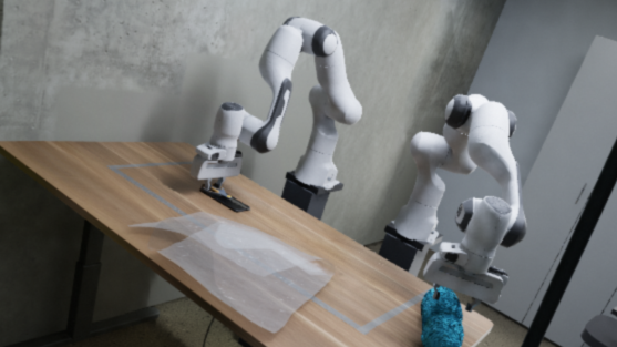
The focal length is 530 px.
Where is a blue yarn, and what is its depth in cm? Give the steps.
Position in the image: (440, 342)
Opposite edges: (422, 322), (461, 322)
Apparent size = 461 − 422 = 39 px
Physical size ≈ 10.2 cm
Depth = focal length × physical size ÷ apparent size = 530 × 10.2 ÷ 39 = 138.6 cm
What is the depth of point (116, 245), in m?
2.20
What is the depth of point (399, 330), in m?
1.41
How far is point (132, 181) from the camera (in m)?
1.70
